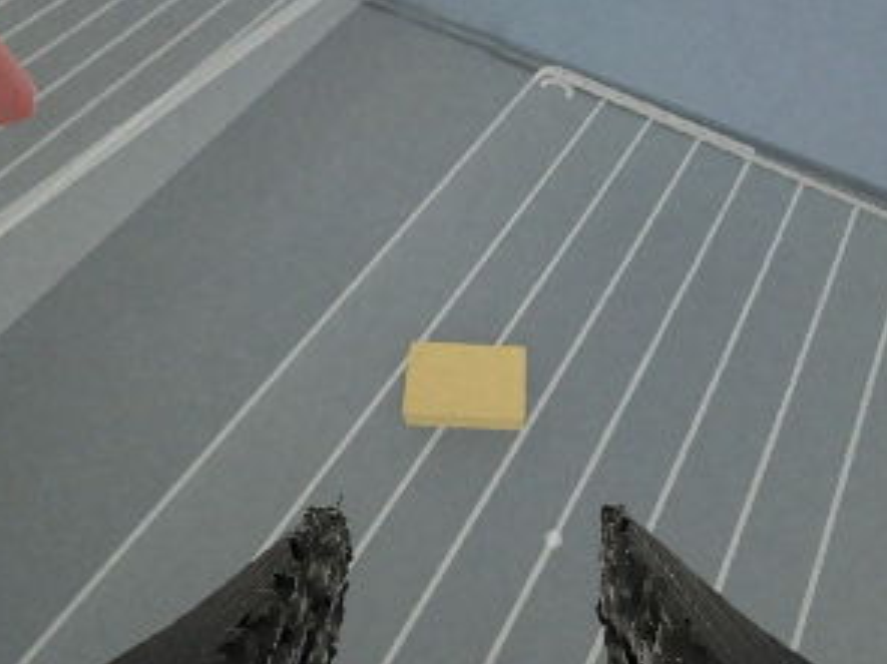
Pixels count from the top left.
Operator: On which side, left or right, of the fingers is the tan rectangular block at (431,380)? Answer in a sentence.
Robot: For alignment with the tan rectangular block at (431,380), the direction of travel is left.
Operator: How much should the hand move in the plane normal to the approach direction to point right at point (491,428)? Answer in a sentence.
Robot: The in-plane displacement from the gripper axis to point (491,428) amounts to 0.4 centimetres to the right and 1.4 centimetres down.
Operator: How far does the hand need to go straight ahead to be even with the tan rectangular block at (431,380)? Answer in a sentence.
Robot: The tan rectangular block at (431,380) lies ahead of the gripper tips, along the gripper axis, by 5.7 centimetres.
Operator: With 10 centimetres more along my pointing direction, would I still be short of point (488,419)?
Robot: nope
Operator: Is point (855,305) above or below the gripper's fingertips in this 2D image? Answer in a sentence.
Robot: In the 2D image, point (855,305) is above the gripper's fingertips.
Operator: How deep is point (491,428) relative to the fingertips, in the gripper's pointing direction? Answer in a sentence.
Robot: In the gripper's forward direction, the gap from the tips to point (491,428) measures 5.4 centimetres.
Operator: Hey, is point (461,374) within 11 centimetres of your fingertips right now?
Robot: yep
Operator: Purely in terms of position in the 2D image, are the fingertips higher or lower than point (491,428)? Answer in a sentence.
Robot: The fingertips are lower in the 2D image.
